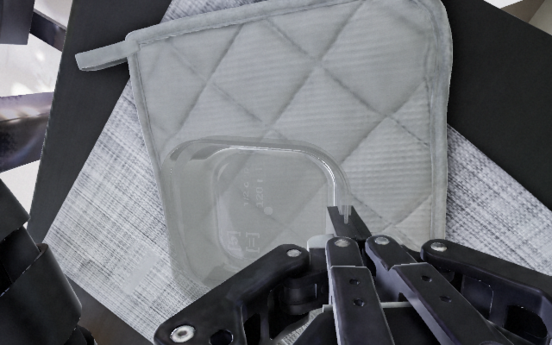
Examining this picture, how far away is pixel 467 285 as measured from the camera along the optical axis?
0.117m

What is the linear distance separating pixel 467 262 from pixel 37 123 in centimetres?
59.6

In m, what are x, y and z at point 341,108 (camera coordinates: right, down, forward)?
(0.042, -0.041, 0.216)

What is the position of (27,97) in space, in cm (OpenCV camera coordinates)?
(-39.4, -11.9, 53.5)

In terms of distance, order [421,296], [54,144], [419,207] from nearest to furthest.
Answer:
[421,296] < [419,207] < [54,144]

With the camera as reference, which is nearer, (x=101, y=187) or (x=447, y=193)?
(x=447, y=193)

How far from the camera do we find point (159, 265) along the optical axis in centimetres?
30.8

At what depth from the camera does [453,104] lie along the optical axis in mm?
212

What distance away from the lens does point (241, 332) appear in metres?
0.083

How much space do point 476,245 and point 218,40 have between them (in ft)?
0.735

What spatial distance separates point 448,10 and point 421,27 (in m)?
0.021

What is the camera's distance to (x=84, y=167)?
11.52 inches

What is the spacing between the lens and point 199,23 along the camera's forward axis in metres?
0.222

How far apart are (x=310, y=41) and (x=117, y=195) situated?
0.207 m

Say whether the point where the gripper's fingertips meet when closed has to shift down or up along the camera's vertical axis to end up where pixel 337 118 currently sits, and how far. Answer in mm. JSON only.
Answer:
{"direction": "up", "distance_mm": 61}

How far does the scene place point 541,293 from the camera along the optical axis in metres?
0.094

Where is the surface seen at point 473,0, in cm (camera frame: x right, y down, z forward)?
(11.3, -9.8, 19.3)

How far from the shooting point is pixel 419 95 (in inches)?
8.09

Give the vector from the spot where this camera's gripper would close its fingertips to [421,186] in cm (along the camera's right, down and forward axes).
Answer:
(6.4, -1.7, 5.1)

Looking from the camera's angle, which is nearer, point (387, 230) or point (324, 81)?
point (324, 81)

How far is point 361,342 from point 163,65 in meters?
0.221

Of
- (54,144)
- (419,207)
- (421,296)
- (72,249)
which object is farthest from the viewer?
(72,249)

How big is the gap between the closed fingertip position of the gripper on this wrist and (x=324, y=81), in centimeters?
9.4

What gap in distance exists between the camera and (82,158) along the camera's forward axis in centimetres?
29.2

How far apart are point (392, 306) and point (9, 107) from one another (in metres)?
0.592

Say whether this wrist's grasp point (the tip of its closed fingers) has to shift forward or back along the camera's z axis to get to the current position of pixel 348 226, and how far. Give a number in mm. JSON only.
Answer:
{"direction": "back", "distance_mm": 27}
